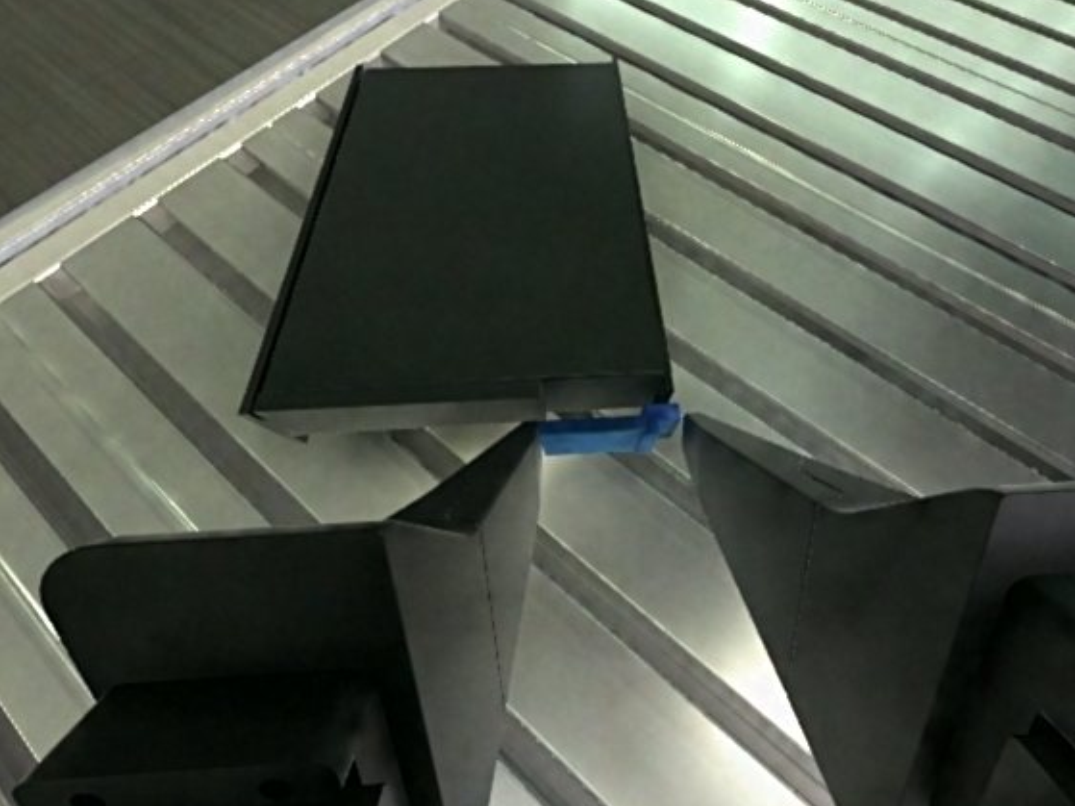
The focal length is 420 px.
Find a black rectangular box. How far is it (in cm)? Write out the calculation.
Location: (506, 204)
Edge pixels: (288, 262), (651, 253)
Apparent size = √((651 - 288)² + (262 - 253)²) = 363 px
True size ≈ 10.6 cm
Depth = focal length · true size / apparent size = 420 · 10.6 / 363 = 12.3 cm
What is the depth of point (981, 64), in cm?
21.6
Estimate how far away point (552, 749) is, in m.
0.11
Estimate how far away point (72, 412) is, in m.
0.14
